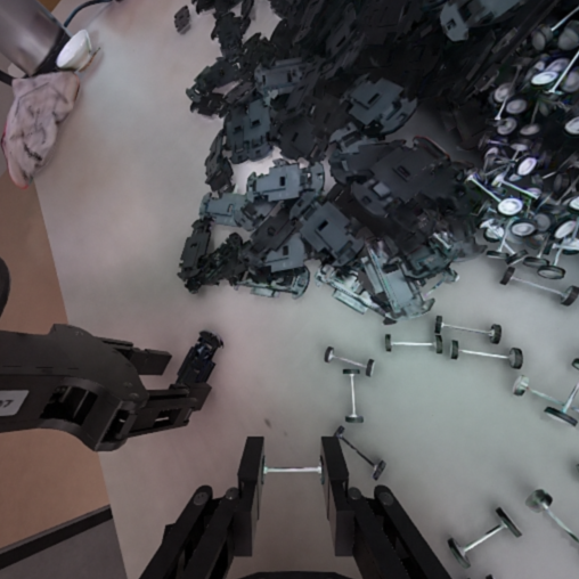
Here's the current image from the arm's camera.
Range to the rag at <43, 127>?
0.508m
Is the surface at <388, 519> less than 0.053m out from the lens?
no
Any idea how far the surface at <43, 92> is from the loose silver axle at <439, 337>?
0.839m
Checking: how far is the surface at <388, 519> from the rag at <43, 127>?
0.766m
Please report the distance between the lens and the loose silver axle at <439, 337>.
0.142m
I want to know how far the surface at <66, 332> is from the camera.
0.154m
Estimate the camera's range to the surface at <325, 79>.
0.219m
